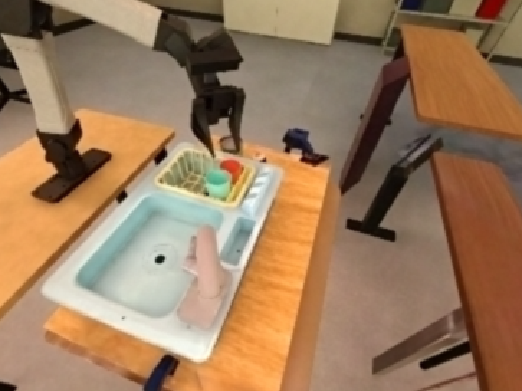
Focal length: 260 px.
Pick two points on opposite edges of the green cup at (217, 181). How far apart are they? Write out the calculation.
Physical span ≈ 6.1 cm
Endpoints: (217, 169), (217, 198)
Span in the image = 198 - 169 = 29 px
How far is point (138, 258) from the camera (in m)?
0.473
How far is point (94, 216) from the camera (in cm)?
61.7
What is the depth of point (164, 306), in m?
0.415
